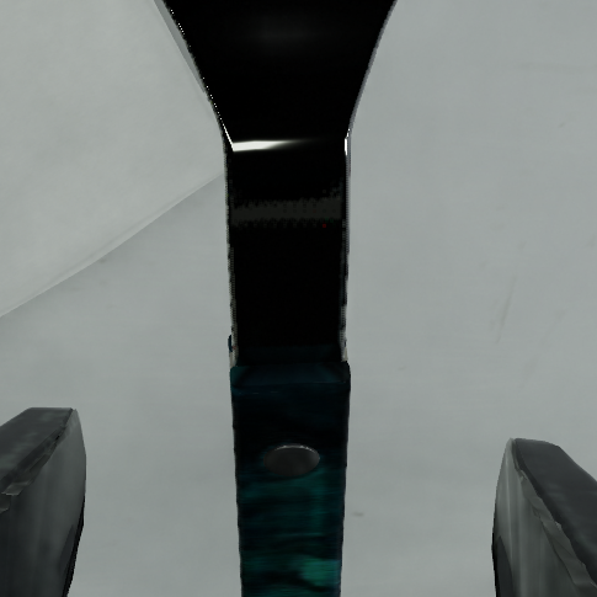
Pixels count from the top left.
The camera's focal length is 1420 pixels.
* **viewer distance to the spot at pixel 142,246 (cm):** 31.3
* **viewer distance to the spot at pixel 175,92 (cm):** 28.7
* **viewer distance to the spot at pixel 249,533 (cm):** 15.9
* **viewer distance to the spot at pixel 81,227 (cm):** 30.1
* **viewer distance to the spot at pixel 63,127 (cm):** 28.4
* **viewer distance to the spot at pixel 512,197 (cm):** 34.1
